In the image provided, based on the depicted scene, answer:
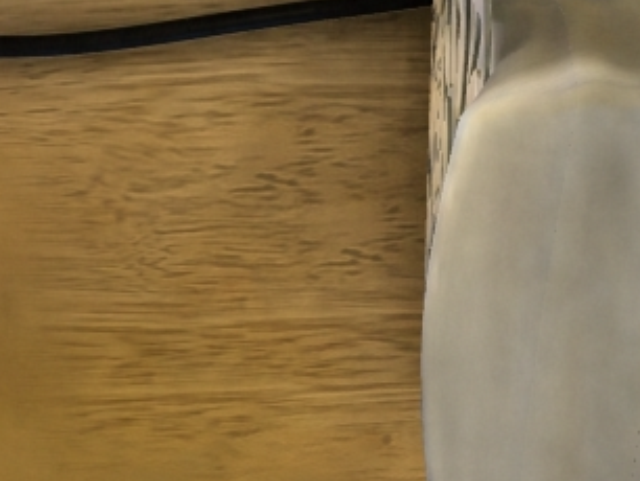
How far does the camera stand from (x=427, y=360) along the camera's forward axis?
0.182 m

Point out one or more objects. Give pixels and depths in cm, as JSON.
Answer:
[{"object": "black power cord", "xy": [306, 15], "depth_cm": 33.4}]

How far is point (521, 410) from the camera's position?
17.8 centimetres

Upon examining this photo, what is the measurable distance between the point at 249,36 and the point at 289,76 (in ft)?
0.053

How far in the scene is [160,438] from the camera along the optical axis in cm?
38.7

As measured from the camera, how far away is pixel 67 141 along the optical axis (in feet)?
1.170

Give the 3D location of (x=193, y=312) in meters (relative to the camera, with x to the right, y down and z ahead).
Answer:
(-0.041, 0.023, 0.372)

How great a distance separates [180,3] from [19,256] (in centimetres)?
9.5

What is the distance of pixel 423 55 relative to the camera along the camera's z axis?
342 mm

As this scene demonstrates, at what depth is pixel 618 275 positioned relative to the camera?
0.545ft

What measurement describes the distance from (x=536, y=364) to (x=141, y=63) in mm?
206

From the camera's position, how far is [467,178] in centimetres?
16.8

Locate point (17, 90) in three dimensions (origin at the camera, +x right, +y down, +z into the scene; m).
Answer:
(-0.090, -0.044, 0.353)

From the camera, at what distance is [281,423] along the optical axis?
38.3 cm

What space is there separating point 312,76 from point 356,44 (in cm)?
1.6
